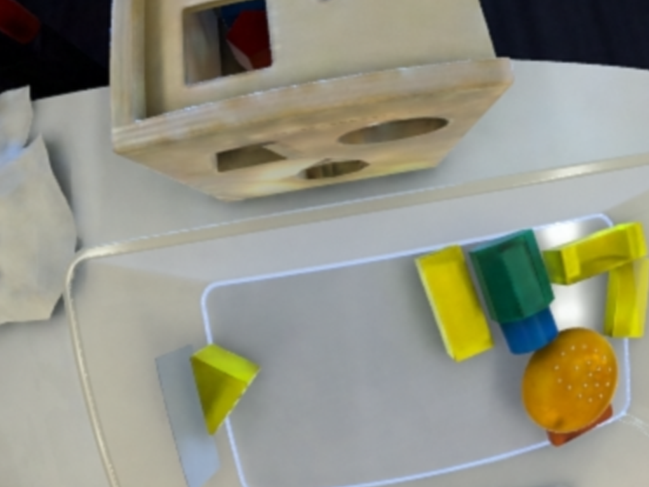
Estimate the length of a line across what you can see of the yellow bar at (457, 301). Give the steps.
Physical size ≈ 2.7 cm
Endpoints: (433, 310), (476, 295)
Size in pixels = √((476 − 433)² + (310 − 295)²) = 46 px
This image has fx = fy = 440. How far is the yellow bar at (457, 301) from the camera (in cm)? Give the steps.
Distance from the camera = focal length × physical size / size in pixels = 440 × 2.7 / 46 = 25.8 cm
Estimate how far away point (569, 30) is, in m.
1.072
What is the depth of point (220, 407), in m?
0.225
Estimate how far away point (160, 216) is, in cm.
27.7
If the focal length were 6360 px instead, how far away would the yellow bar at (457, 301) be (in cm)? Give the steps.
Distance from the camera = focal length × physical size / size in pixels = 6360 × 2.7 / 46 = 373.3 cm
